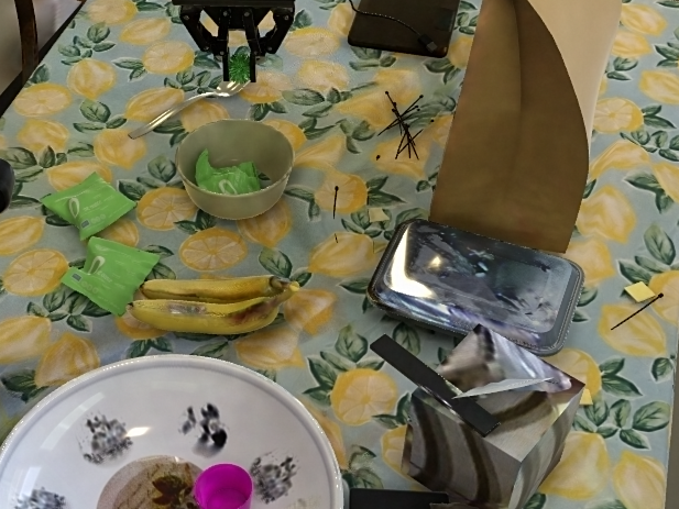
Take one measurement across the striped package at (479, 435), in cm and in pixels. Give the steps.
True size ≈ 16.2 cm
Edge pixels: (442, 492), (534, 355)
Size in pixels = sqrt((534 - 442)^2 + (492 - 355)^2) = 165 px
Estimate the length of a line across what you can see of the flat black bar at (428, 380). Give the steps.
True size ≈ 14.5 cm
Edge pixels: (376, 340), (493, 430)
Size in pixels = sqrt((493 - 376)^2 + (430 - 340)^2) = 148 px
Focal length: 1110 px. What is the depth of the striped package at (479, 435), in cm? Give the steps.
Distance = focal length * true size / size in pixels = 1110 * 16.2 / 165 = 109.0 cm
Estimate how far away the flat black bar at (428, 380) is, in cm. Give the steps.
Distance = focal length * true size / size in pixels = 1110 * 14.5 / 148 = 108.8 cm
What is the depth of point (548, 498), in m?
1.098
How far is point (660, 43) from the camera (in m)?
1.599
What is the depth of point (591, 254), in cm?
132.0
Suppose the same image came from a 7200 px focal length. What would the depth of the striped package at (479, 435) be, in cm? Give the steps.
Distance = focal length * true size / size in pixels = 7200 * 16.2 / 165 = 706.9 cm
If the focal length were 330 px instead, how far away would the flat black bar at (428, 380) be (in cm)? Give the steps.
Distance = focal length * true size / size in pixels = 330 * 14.5 / 148 = 32.3 cm
